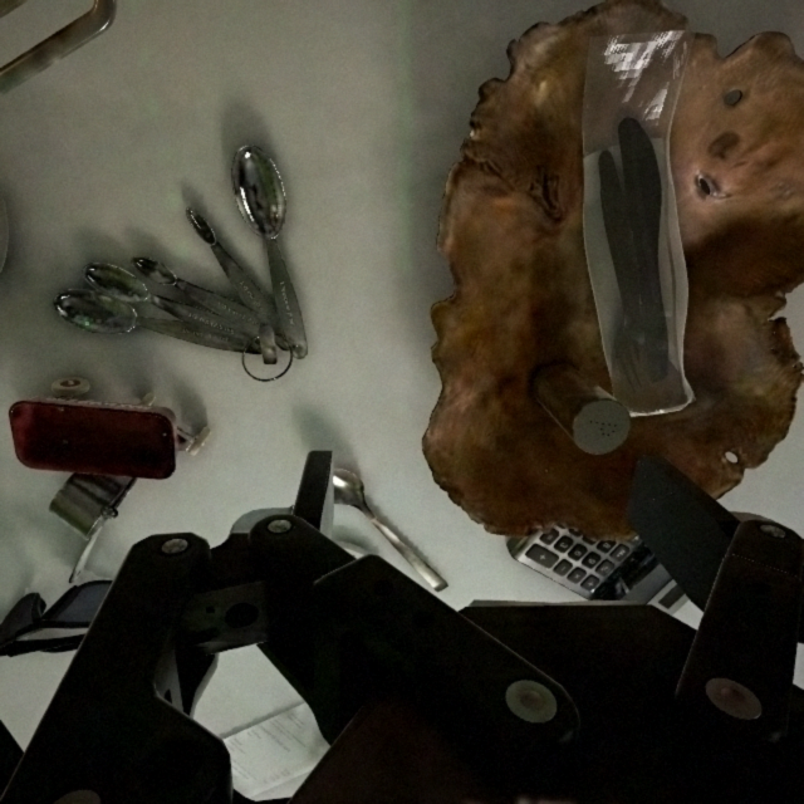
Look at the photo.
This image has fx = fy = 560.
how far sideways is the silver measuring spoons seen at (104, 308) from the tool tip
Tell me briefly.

Looks like 20.4 centimetres to the left.

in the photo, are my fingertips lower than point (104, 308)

Yes.

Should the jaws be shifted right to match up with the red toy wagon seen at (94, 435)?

no

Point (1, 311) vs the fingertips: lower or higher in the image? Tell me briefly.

Point (1, 311) is higher in the image.

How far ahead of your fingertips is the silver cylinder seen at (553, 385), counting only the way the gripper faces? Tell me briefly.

17.4 centimetres more.

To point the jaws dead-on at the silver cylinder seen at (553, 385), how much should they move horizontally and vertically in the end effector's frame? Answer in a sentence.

Aligning the claw with the silver cylinder seen at (553, 385) in the gripper's own frame takes 8.0 centimetres to the right and 3.3 centimetres down.

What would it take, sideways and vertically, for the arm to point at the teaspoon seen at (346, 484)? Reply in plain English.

5.4 centimetres to the left and 12.5 centimetres down in the tool frame.

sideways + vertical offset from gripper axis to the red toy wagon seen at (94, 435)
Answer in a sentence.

In the end effector's frame, pointing the fingers straight at the red toy wagon seen at (94, 435) calls for a shift of 21.7 centimetres to the left and 7.1 centimetres down.

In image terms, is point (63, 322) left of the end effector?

yes

